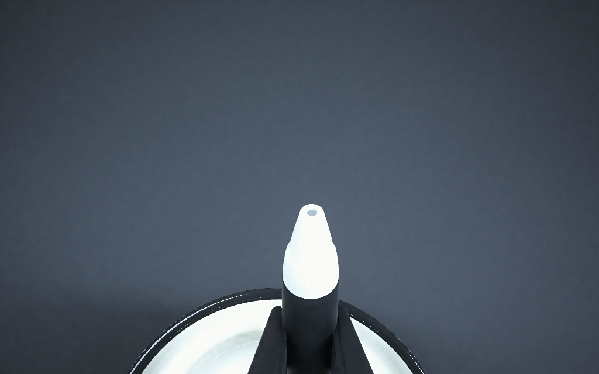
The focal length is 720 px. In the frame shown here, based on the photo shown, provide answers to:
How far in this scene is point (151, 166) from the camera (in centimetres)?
30.1

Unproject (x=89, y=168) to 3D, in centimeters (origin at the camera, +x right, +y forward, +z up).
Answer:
(-8.8, 29.9, 0.8)

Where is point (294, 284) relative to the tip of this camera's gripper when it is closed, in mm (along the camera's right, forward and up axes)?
(-3, -26, 13)

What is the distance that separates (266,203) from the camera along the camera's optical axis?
301mm

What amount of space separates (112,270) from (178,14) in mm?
115

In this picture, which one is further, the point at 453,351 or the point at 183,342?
the point at 453,351

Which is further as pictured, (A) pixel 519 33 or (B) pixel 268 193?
(A) pixel 519 33

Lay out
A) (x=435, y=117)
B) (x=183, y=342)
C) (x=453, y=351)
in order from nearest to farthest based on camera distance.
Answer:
1. (x=183, y=342)
2. (x=453, y=351)
3. (x=435, y=117)

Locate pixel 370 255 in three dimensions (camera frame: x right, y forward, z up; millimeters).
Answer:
(30, 299, -29)

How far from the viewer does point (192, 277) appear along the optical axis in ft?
0.96

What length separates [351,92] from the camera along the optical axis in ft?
1.03

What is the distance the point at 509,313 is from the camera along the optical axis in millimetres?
297

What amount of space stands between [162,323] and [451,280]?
120mm

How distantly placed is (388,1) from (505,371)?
16.9 cm

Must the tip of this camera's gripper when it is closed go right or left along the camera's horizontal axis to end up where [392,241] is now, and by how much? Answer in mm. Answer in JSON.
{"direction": "right", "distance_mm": 36}

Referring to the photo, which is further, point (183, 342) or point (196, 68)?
point (196, 68)

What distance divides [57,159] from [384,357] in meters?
0.17

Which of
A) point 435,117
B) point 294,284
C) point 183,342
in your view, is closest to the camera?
point 294,284

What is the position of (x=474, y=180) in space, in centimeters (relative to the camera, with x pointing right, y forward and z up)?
(7.5, 30.9, 0.3)

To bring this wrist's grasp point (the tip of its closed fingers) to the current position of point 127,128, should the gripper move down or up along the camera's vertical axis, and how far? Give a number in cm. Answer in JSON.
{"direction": "up", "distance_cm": 5.5}

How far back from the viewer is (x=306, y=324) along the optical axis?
135mm

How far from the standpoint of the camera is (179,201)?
298 millimetres

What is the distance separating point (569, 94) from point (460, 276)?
0.321 ft

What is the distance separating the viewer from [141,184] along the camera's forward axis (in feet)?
0.98

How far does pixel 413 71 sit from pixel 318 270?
21.1 cm

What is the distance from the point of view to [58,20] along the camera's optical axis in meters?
0.31

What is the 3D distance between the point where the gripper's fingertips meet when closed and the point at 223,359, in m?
0.13
